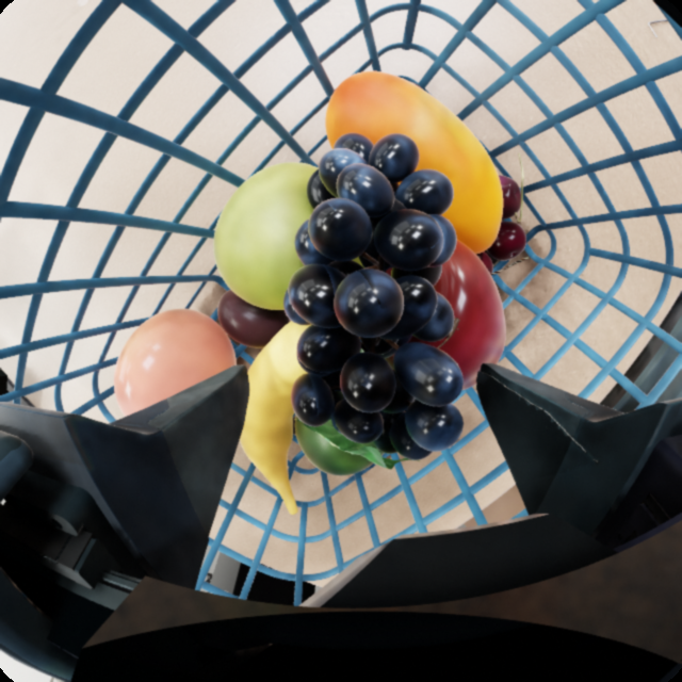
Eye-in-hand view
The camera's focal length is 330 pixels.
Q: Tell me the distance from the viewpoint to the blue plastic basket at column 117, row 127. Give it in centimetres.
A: 6.2 cm or so.
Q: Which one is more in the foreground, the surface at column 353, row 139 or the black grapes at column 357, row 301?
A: Going with the black grapes at column 357, row 301.
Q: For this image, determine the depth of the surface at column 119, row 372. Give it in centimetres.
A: Roughly 13.2 cm.
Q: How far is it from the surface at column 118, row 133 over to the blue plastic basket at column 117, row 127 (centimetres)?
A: Close to 0.3 cm.
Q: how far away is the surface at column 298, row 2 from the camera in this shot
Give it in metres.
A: It's roughly 0.129 m from the lens.
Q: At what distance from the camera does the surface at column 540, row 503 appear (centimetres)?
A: It's 7.0 cm away.
